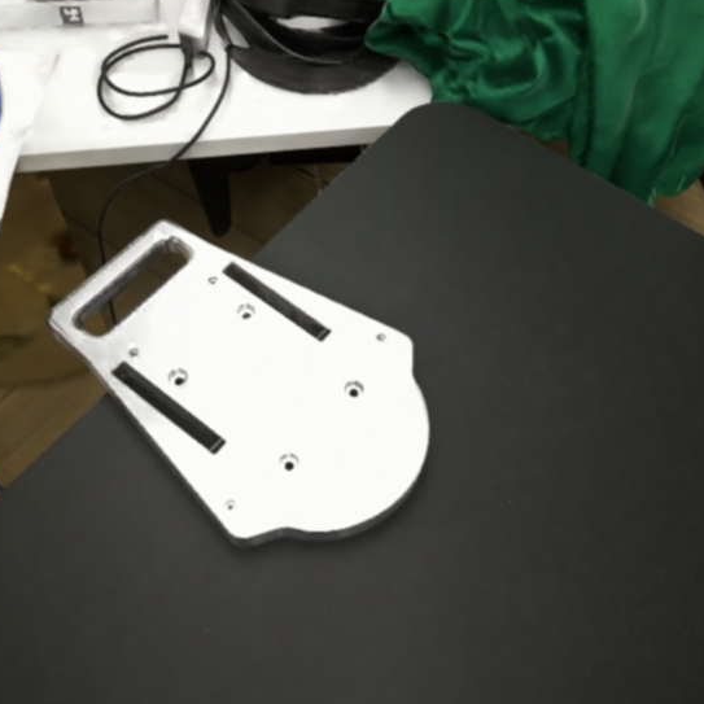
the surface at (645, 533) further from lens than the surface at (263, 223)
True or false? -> False.
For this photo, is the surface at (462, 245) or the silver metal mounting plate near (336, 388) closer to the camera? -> The silver metal mounting plate near (336, 388).
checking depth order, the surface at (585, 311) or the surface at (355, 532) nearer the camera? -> The surface at (355, 532).
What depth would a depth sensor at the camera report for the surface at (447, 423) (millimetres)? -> 573mm.
